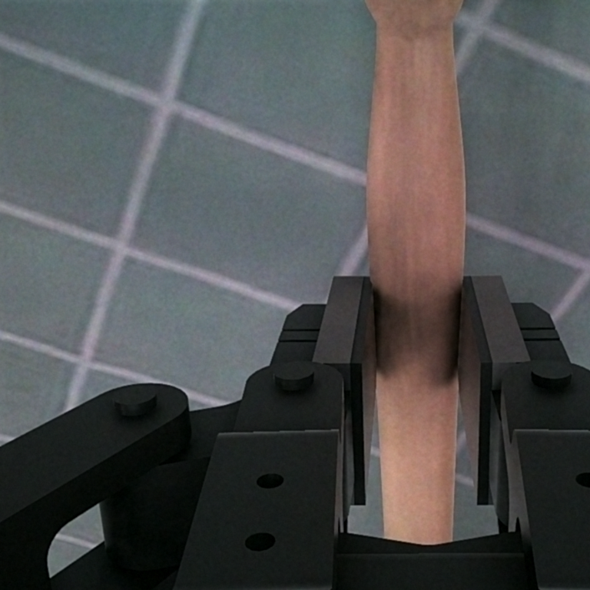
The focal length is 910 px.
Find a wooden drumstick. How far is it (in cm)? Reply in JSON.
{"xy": [421, 495], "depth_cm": 17.9}
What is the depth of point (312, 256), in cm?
19.4
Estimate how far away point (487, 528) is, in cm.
25.4
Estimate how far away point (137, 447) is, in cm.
10.0
